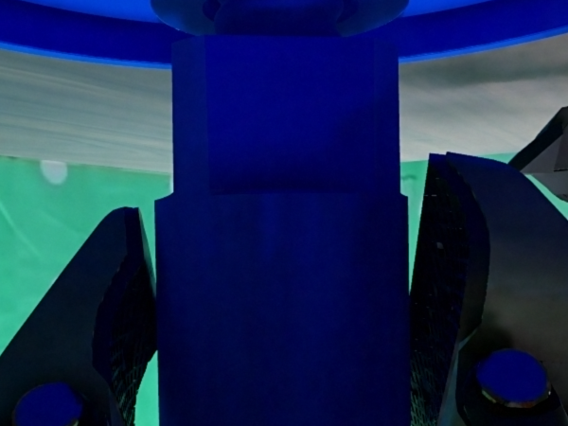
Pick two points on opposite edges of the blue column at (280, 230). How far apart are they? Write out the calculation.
Real span ~ 4.0 cm
Edge pixels: (155, 232), (408, 228)
Apparent span = sqrt((408 - 155)**2 + (232 - 228)**2) = 253 px
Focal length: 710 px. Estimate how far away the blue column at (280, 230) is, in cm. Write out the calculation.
Distance from the camera = focal length * real span / apparent span = 710 * 4.0 / 253 = 11.2 cm
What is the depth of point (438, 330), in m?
0.106
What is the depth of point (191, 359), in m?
0.105
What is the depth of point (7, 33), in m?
0.181
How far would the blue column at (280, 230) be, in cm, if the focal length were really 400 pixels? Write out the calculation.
Distance from the camera = focal length * real span / apparent span = 400 * 4.0 / 253 = 6.3 cm
